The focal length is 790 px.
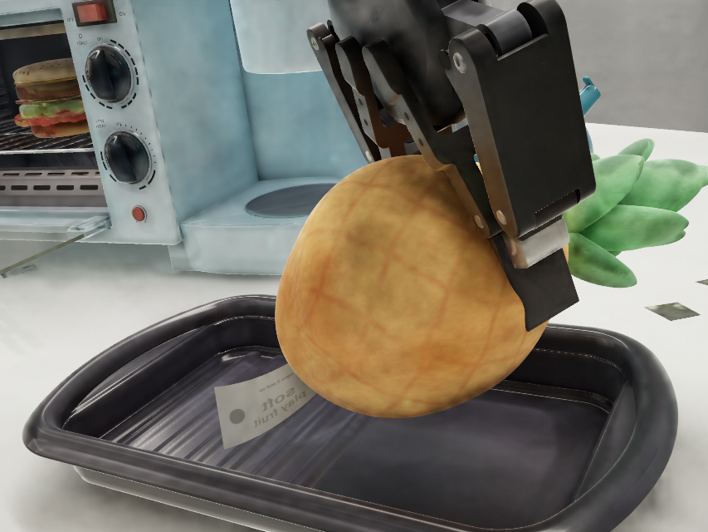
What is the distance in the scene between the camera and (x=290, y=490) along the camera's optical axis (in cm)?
25.4

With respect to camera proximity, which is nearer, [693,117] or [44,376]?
[44,376]

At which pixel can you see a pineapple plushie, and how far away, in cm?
(400, 307), 23.5 cm

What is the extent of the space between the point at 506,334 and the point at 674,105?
0.984 m

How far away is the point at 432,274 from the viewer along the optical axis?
236 mm

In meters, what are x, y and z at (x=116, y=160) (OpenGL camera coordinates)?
(-0.155, 0.069, -0.520)

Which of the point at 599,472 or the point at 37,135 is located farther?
the point at 37,135

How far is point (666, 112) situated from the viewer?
112.7cm

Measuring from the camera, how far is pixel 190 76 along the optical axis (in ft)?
1.797

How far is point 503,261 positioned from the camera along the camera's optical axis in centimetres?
24.7

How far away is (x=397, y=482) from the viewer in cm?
29.8

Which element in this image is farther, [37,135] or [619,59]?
[619,59]

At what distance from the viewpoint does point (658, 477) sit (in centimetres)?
24.4

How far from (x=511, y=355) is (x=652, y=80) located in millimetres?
992

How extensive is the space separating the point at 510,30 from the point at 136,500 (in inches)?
9.04

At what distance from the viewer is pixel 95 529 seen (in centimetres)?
30.0

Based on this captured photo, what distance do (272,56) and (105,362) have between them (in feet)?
0.621

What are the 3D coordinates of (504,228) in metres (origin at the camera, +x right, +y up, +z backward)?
(0.043, 0.011, -0.223)
